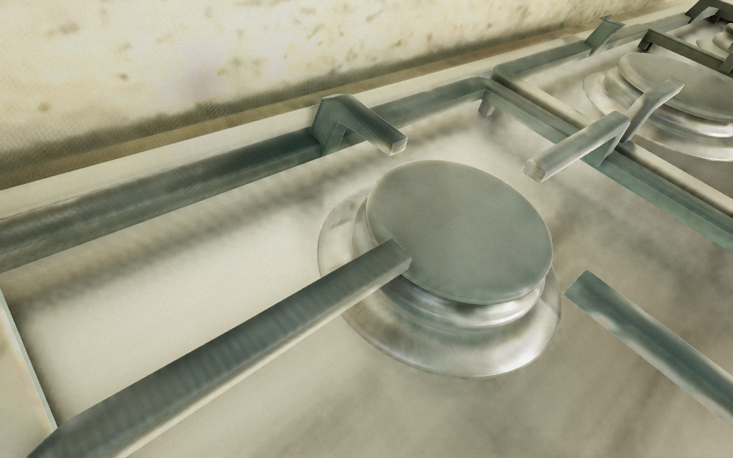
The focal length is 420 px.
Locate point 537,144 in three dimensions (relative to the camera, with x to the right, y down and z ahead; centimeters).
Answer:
(11.2, -5.6, 27.6)

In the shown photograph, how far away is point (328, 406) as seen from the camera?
0.134 metres

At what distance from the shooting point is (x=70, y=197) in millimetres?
161

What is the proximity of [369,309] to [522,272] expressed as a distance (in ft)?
0.189

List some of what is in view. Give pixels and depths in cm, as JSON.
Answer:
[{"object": "burner cap", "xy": [449, 249], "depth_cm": 15.3}, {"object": "hob pan grate", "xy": [248, 162], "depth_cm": 17.9}]

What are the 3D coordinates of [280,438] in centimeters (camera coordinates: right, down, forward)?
(-2.6, 6.2, 12.5)

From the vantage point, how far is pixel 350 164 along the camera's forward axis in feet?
0.736

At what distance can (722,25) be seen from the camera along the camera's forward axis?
2.025 ft

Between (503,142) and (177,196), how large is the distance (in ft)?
0.652

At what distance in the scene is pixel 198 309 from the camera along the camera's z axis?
0.150m

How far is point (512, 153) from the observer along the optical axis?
262 mm

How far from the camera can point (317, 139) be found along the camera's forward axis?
7.84 inches

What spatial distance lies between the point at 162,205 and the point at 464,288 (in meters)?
0.116

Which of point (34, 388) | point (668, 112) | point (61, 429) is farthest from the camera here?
point (668, 112)

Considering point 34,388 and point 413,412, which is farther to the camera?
point 413,412

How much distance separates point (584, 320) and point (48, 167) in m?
0.244

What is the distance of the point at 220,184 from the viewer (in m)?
0.172

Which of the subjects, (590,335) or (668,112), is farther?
(668,112)
